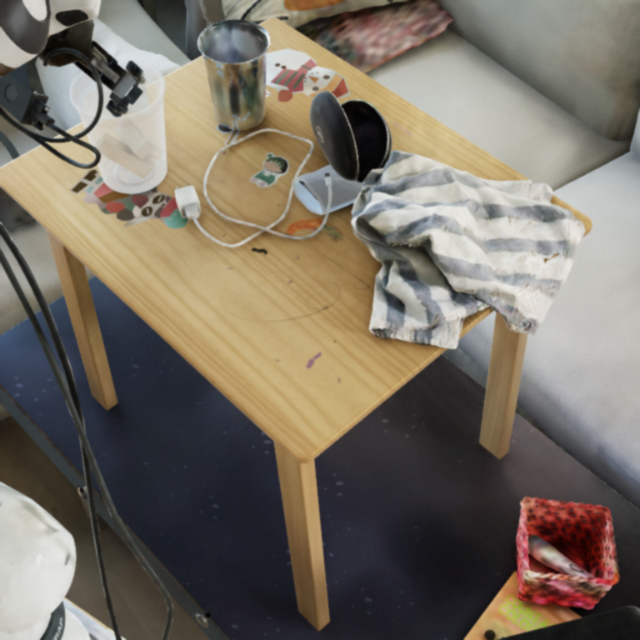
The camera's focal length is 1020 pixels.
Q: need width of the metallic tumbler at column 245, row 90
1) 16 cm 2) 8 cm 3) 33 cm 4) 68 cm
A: 2
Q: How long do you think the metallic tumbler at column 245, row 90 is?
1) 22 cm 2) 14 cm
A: 2
